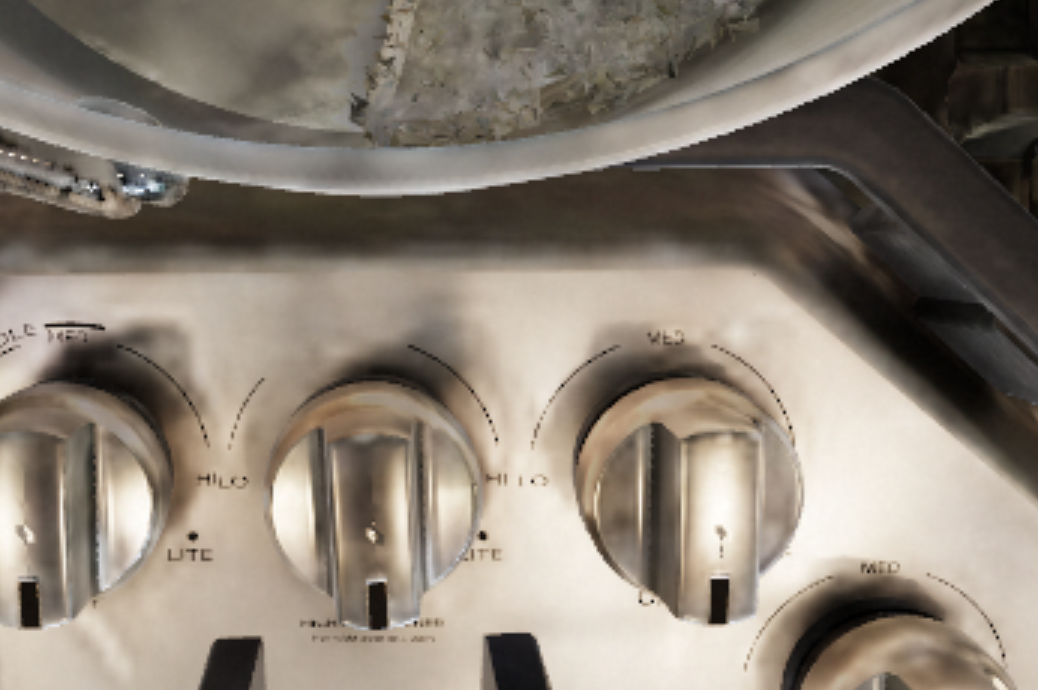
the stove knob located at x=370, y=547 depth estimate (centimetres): 22
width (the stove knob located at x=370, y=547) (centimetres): 4
